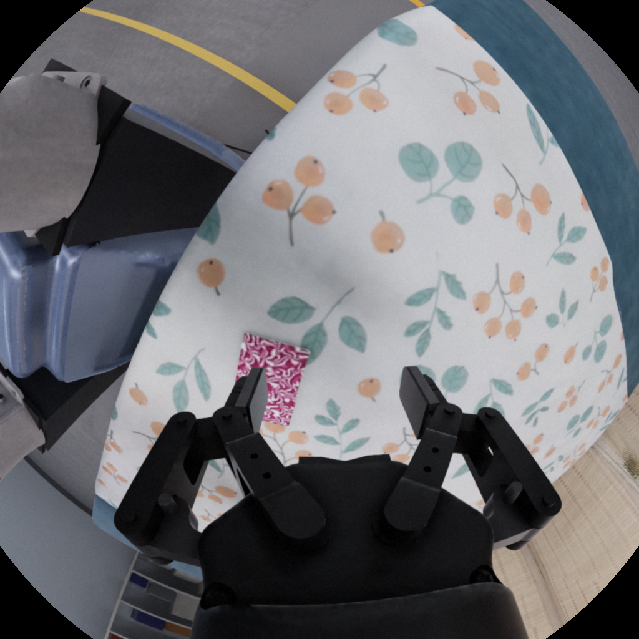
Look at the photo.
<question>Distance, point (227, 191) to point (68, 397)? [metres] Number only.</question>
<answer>0.524</answer>
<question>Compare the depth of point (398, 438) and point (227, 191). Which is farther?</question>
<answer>point (398, 438)</answer>
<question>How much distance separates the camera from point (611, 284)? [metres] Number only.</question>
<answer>0.191</answer>
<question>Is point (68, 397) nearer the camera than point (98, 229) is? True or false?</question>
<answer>False.</answer>
